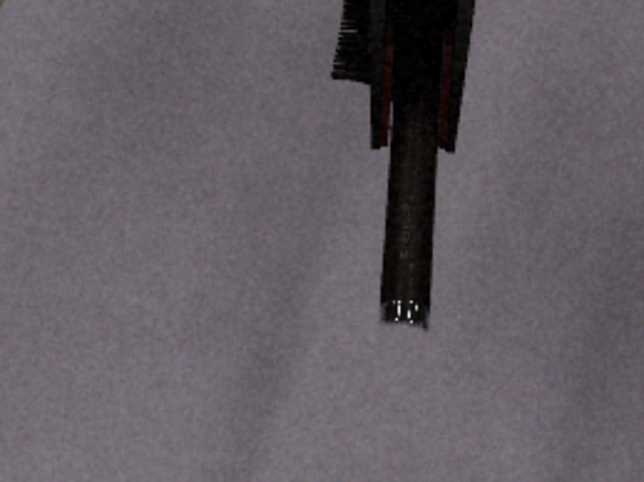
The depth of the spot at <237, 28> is 72.9 centimetres.
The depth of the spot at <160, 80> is 71.7 centimetres.
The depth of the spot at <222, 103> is 71.0 centimetres.
